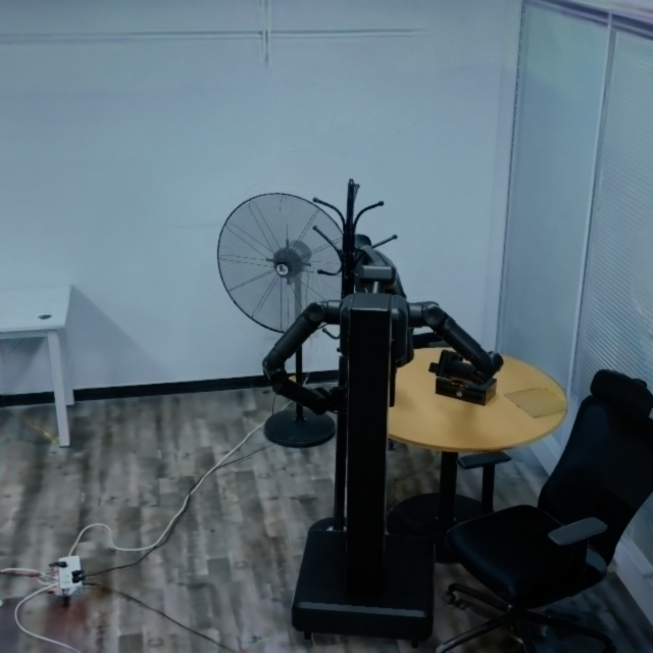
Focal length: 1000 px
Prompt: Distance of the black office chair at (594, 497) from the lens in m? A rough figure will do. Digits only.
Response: 4.0

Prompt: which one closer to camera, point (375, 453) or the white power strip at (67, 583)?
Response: point (375, 453)

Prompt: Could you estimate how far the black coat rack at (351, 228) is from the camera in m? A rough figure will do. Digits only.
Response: 4.2

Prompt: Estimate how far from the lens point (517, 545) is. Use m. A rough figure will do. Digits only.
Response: 3.9

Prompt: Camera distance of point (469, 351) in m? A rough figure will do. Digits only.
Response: 3.9

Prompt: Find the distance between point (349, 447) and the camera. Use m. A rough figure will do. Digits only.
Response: 3.8

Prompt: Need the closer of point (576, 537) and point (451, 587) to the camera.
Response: point (576, 537)

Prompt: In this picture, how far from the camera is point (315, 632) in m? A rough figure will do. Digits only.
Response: 4.0

